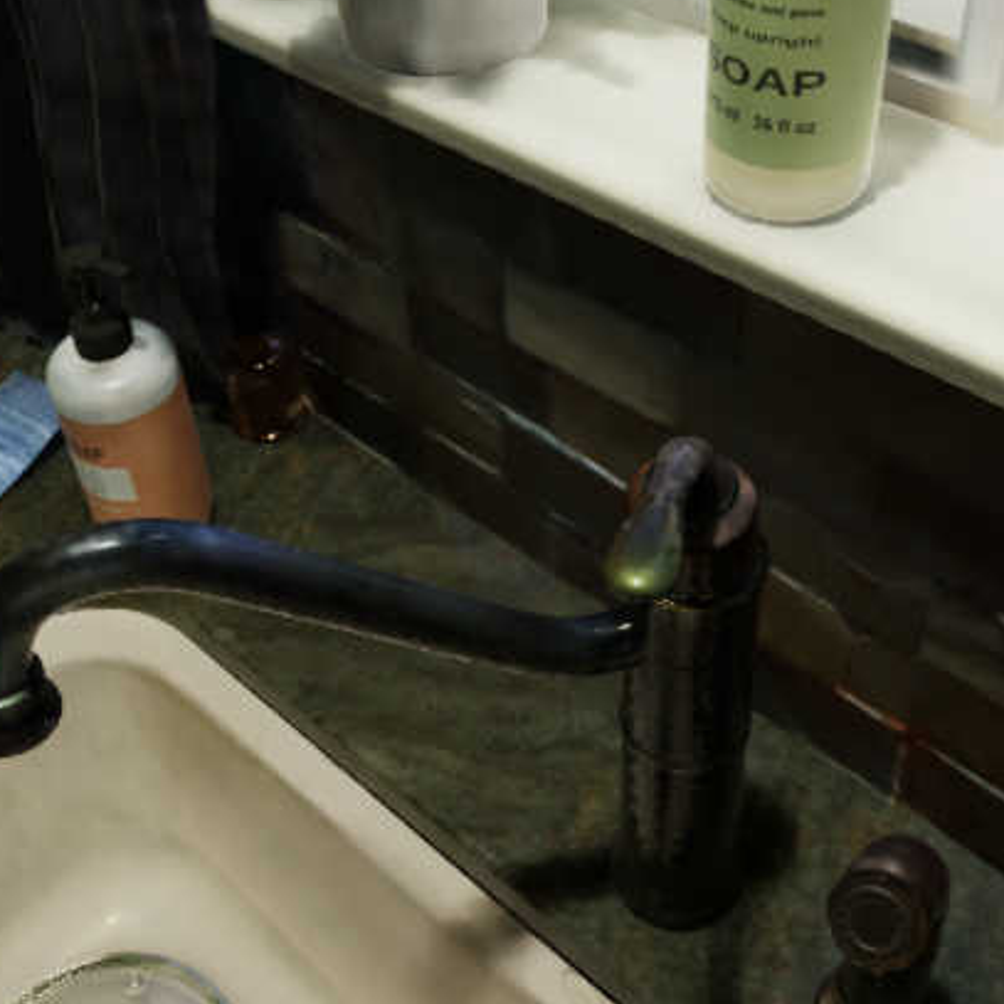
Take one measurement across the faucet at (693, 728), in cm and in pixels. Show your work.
True size ≈ 4.9 cm
Edge pixels: (619, 723), (749, 733)
Size in the image = √((749 − 619)² + (733 − 723)²) = 130 px
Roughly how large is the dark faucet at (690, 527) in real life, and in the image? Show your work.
True size ≈ 4.8 cm
Edge pixels: (624, 507), (759, 548)
Size in the image = √((759 − 624)² + (548 − 507)²) = 141 px
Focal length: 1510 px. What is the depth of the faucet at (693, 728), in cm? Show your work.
Distance = focal length × true size ÷ size in the image = 1510 × 4.9 ÷ 130 = 56.9 cm
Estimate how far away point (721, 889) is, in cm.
62.1
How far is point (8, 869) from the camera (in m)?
0.844
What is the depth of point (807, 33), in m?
0.490
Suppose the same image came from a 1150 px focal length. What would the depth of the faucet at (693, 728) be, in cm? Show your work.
Distance = focal length × true size ÷ size in the image = 1150 × 4.9 ÷ 130 = 43.3 cm
